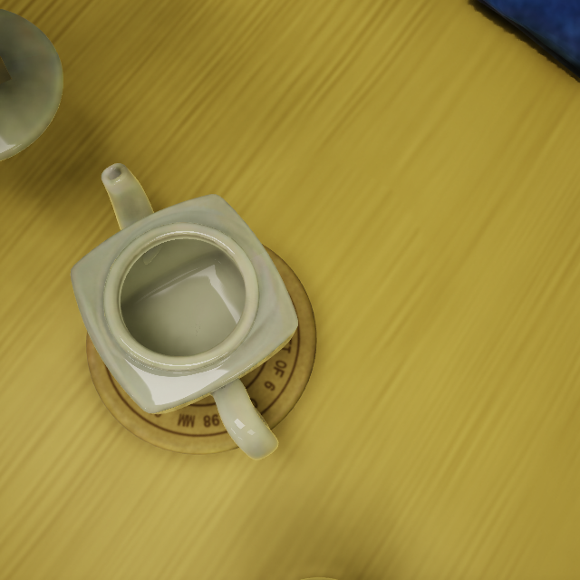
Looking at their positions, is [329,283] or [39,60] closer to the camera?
[39,60]

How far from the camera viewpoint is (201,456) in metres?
0.272

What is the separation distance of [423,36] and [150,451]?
9.43 inches

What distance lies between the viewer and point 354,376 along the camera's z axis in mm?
284

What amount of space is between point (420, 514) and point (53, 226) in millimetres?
204

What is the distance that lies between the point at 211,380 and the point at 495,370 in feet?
0.458

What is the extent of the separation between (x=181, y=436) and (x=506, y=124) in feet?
0.699

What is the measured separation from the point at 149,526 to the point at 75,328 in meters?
0.089

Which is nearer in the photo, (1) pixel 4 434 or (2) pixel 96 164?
(1) pixel 4 434

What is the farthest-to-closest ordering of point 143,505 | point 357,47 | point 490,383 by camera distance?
point 357,47, point 490,383, point 143,505

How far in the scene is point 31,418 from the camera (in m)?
0.272

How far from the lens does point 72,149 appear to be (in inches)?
11.92

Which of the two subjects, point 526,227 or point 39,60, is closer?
point 39,60

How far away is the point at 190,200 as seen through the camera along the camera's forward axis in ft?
0.746

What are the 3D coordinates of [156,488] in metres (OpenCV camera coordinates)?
(-0.055, 0.082, 0.268)

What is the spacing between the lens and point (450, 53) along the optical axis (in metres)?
0.327

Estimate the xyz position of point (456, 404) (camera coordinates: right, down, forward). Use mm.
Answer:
(73, 50, 283)

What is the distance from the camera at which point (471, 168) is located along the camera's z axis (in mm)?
312

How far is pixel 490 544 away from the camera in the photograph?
0.270m

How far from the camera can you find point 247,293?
0.215 m

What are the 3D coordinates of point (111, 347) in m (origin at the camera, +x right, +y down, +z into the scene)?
(-0.058, 0.019, 0.212)

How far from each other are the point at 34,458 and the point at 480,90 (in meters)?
0.267

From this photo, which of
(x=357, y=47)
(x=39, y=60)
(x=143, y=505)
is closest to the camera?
(x=39, y=60)
